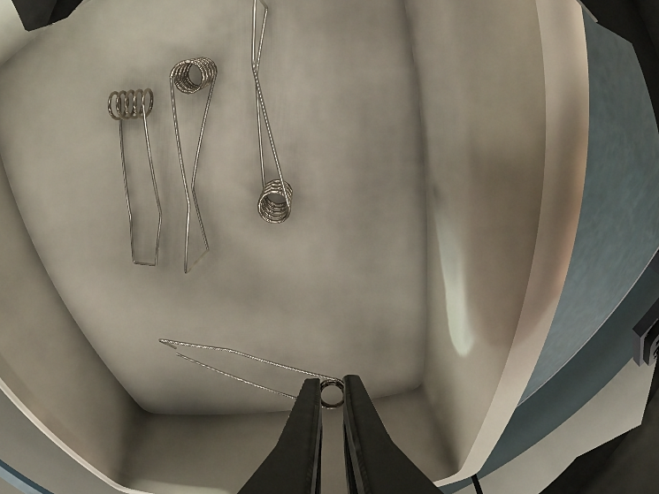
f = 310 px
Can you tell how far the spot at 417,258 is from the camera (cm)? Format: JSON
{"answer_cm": 11.5}
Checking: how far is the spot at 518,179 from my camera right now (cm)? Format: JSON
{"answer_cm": 5.3}
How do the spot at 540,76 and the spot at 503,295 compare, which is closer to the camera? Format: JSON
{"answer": "spot at 540,76"}
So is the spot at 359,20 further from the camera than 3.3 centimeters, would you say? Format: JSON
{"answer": true}
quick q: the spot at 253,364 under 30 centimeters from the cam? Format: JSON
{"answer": true}
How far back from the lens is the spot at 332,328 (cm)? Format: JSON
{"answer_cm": 12.7}
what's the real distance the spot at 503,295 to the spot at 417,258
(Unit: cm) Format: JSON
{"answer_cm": 5.0}
